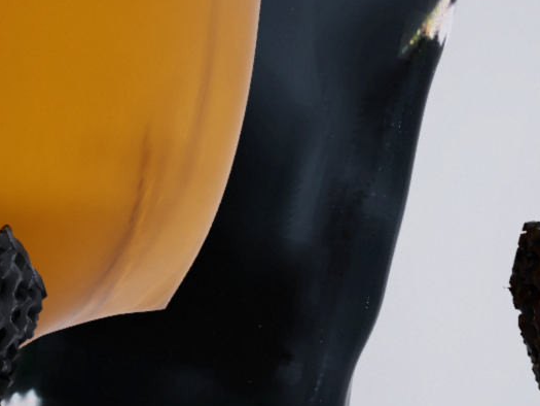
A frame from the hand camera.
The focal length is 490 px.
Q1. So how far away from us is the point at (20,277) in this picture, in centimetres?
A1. 8.7 centimetres.

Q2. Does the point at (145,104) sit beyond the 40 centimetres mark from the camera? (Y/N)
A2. N.

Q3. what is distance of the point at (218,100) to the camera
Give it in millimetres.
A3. 249 millimetres.

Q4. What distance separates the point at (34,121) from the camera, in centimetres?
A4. 12.6 centimetres.

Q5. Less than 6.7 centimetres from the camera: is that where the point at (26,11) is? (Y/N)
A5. N.

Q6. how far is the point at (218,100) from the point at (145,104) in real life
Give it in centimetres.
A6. 8.1 centimetres.

